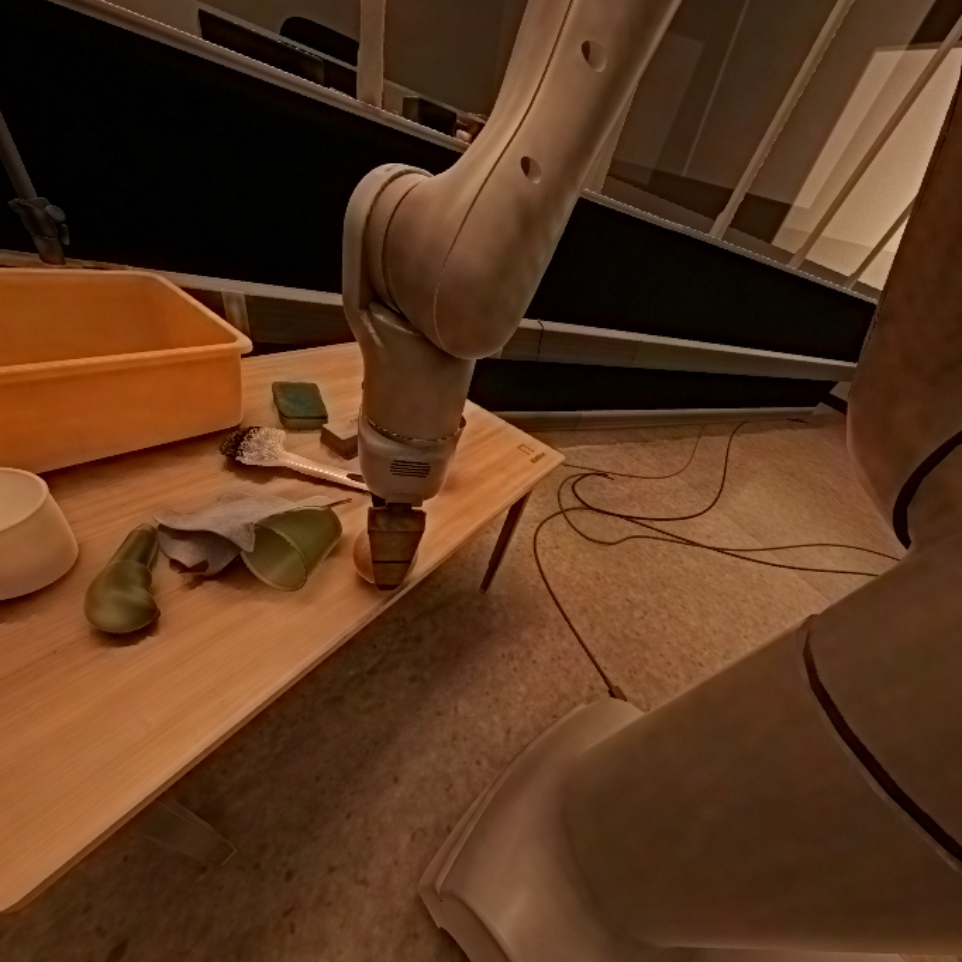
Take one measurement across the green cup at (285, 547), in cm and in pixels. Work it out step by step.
True span ≈ 9.3 cm
Edges: (260, 580), (315, 509)
Span in pixels = √((315 − 260)² + (580 − 509)²) = 90 px
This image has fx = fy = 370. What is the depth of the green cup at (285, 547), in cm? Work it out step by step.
Distance from the camera = focal length × true span ÷ span in pixels = 370 × 9.3 ÷ 90 = 38.2 cm
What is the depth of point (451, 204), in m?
0.187
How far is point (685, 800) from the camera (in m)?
0.268
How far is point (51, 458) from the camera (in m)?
0.417
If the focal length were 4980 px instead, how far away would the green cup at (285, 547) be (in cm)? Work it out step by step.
Distance from the camera = focal length × true span ÷ span in pixels = 4980 × 9.3 ÷ 90 = 514.6 cm
